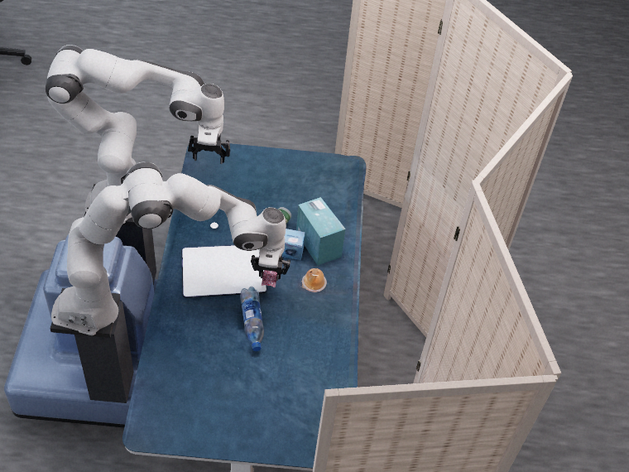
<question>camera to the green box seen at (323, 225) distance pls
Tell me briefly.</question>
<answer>Roughly 3.28 m.</answer>
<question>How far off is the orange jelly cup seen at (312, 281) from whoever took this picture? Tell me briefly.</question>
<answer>Around 3.27 m.</answer>
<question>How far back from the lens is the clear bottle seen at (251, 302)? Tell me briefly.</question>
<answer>Close to 3.17 m.</answer>
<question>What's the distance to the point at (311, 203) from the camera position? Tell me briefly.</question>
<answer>Its depth is about 3.35 m.</answer>
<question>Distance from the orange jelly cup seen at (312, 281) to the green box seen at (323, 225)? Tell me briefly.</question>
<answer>They're about 0.21 m apart.</answer>
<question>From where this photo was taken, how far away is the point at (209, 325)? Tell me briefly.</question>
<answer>Roughly 3.17 m from the viewpoint.</answer>
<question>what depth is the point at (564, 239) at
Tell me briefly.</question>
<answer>It's roughly 4.52 m from the lens.</answer>
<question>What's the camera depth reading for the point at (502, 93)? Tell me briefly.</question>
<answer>About 2.93 m.</answer>
